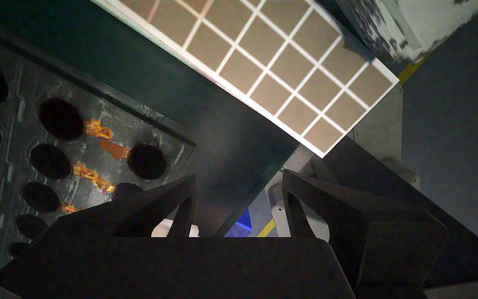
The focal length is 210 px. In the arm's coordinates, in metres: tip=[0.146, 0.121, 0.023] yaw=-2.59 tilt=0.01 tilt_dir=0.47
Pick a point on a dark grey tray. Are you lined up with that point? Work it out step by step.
Dark grey tray: pixel (16, 119)
Going straight down, the gripper lands at: (240, 129)
Gap right in the picture ≈ -0.218 m
Gap up in the picture ≈ 0.013 m
Picture right, in the arm's axes = (cos(yaw), sin(yaw)) = (cos(-2.59), sin(-2.59)) = (-0.852, -0.524)
Picture up, in the arm's axes = (-sin(yaw), cos(yaw)) = (0.524, -0.852)
Move = gap right × picture right + gap up × picture up = -0.218 × (-0.852, -0.524) + 0.013 × (0.524, -0.852) = (0.193, 0.103) m
New position = tip + move = (0.146, 0.121) + (0.193, 0.103) = (0.339, 0.224) m
Distance to move = √(0.193² + 0.103²) = 0.219 m
Lined up (within 0.02 m)? 0.219 ≥ 0.02, so no
